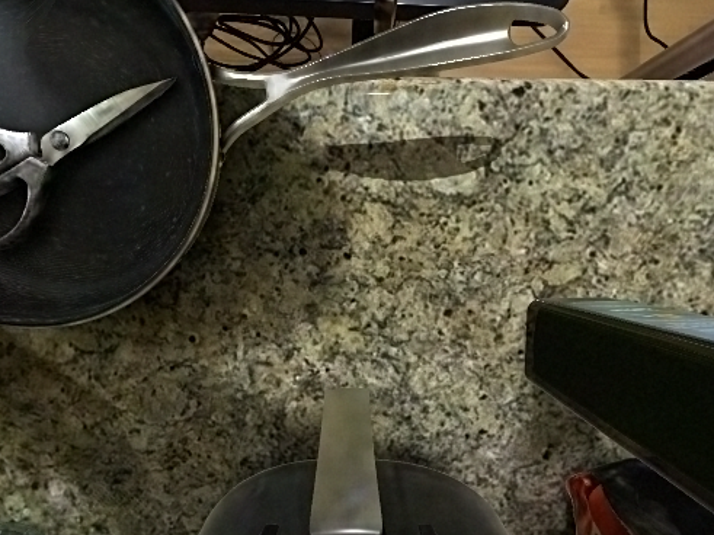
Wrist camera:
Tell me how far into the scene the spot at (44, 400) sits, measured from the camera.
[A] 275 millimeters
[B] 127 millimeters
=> A
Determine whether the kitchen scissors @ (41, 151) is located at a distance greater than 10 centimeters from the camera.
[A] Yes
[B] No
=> A
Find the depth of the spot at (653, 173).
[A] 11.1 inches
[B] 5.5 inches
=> A
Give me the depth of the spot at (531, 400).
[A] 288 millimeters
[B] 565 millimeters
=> A
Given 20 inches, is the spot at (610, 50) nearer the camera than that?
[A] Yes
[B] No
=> B
